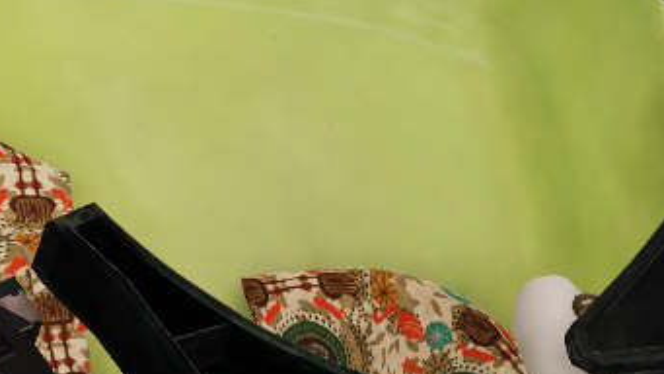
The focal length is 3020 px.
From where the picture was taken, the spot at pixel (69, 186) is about 0.937 m away.
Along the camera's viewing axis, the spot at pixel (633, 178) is 0.950 m out.
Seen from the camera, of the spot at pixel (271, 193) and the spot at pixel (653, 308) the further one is the spot at pixel (271, 193).
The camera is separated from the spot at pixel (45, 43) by 0.970 m.
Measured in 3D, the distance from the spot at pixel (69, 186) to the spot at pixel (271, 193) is 0.069 m.
